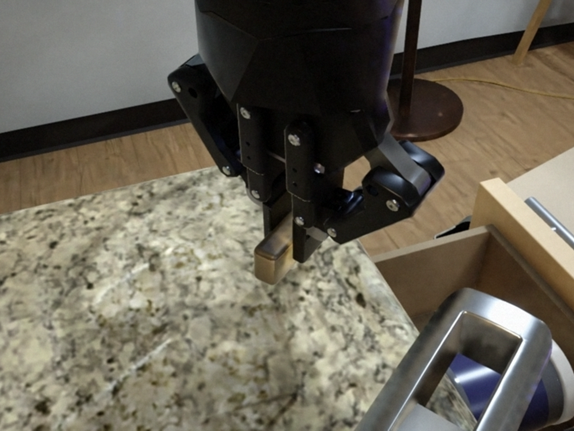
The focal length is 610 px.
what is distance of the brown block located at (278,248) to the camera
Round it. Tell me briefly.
From where the picture was taken, the brown block located at (278,248) is about 31cm away.

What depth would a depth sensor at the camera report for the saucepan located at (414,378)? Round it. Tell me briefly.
The z-distance from the camera to the saucepan located at (414,378) is 10cm.

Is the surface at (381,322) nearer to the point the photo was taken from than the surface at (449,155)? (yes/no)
yes

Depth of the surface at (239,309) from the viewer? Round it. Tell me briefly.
The surface at (239,309) sits 34cm from the camera.

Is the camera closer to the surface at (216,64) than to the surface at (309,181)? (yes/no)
yes

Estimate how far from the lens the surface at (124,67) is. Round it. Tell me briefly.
The surface at (124,67) sits 189cm from the camera.

